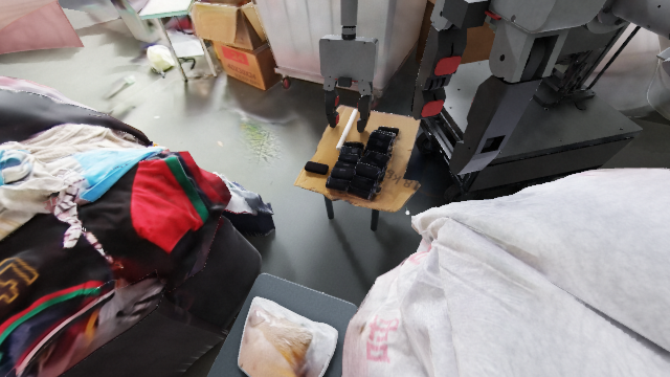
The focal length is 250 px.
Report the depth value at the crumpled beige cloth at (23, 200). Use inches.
roughly 18.7 inches

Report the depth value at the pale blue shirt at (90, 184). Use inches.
roughly 21.2 inches

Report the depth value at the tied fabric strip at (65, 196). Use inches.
roughly 19.8 inches

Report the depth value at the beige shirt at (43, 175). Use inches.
roughly 20.4 inches

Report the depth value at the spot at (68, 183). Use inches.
roughly 19.9 inches

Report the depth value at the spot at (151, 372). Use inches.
roughly 27.5 inches

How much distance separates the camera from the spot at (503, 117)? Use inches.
roughly 10.7 inches

